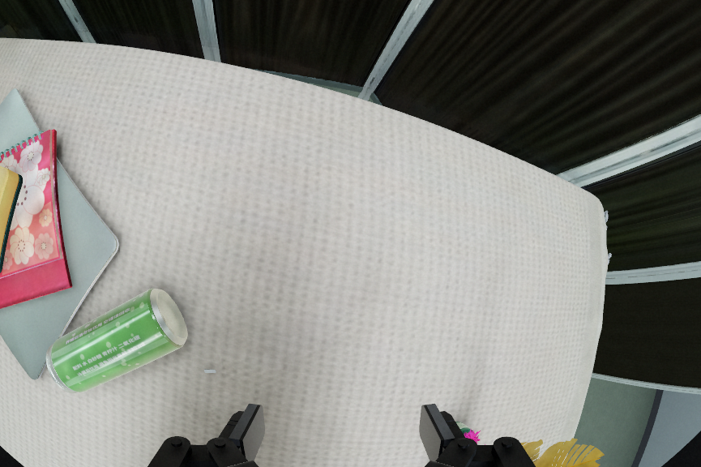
move needed by the fingertips to reach the red desk calendar seen at column 28, row 270, gripper frame
[A] right by 32.1 cm, then down by 5.4 cm, then forward by 4.4 cm
[B] right by 32.1 cm, then up by 5.4 cm, then forward by 4.4 cm
[C] left by 32.1 cm, then down by 5.4 cm, then forward by 4.4 cm
[D] left by 32.1 cm, then up by 5.4 cm, then forward by 4.4 cm

D

How far is the gray laptop seen at column 88, row 259 in front of your fingers, counting only the gripper's forward direction?
[A] 10.4 cm
[B] 7.1 cm

B

What left/right and up/down correction puts the gray laptop seen at column 88, row 259 dead ahead of the jaws?
[A] right by 24.3 cm, then down by 7.3 cm
[B] left by 24.3 cm, then up by 7.3 cm
[C] left by 24.3 cm, then down by 7.3 cm
[D] right by 24.3 cm, then up by 7.3 cm

B

Does the yellow block seen at column 0, row 202 lie on the left-hand or right-hand side of the gripper?
[A] right
[B] left

B

Please say if the green drink can seen at column 166, row 330 is on the left or right of the tool.
[A] left
[B] right

A

What is the Euclidean distance from the gripper fingertips to pixel column 176, row 409?
[A] 20.1 cm
[B] 9.5 cm
[C] 4.5 cm

A

How long is a straight line from the fingertips to pixel column 23, row 335?
[A] 34.3 cm
[B] 362.2 cm
[C] 75.3 cm
[D] 165.1 cm

A

How far past the fingertips, in the pointing direction, is the yellow block seen at column 0, row 202 (centimeters)?

1.4 cm

